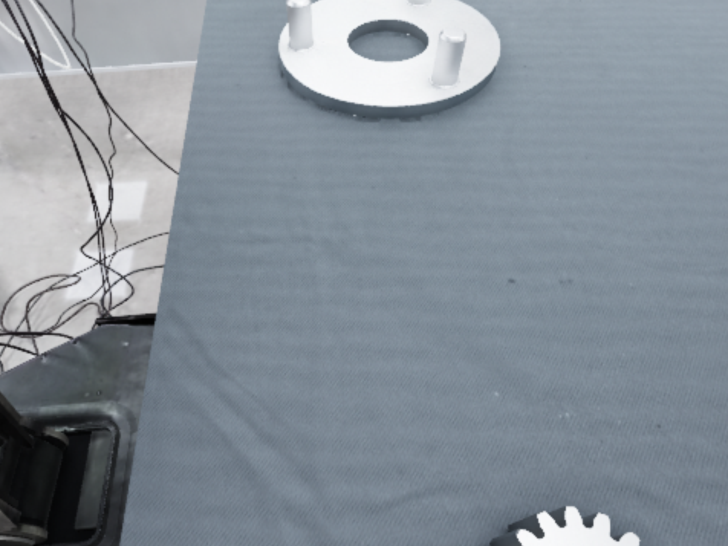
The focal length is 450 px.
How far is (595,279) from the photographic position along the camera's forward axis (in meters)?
0.205

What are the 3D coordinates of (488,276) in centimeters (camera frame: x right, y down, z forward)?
(5.3, 0.3, 20.4)

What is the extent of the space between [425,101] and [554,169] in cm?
7.8

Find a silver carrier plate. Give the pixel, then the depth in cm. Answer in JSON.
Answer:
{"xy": [401, 87], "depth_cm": 27.6}

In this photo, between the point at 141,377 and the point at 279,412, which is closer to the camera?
the point at 279,412

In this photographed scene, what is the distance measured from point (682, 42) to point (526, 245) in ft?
0.698

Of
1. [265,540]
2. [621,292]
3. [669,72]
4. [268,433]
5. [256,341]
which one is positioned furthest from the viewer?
[669,72]

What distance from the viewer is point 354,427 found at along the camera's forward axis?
0.518 feet

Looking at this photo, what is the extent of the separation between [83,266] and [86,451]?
2.593ft

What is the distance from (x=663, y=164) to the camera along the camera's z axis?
0.253 m

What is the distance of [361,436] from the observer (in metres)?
0.156

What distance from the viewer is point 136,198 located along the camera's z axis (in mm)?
1501

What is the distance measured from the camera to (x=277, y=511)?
0.138 metres

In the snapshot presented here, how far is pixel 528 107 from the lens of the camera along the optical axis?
28.1cm

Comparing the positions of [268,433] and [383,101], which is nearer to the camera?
[268,433]

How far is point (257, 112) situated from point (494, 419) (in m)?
0.213

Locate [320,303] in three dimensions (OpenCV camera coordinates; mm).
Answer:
(-20, 14, 191)

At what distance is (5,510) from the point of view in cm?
50.8
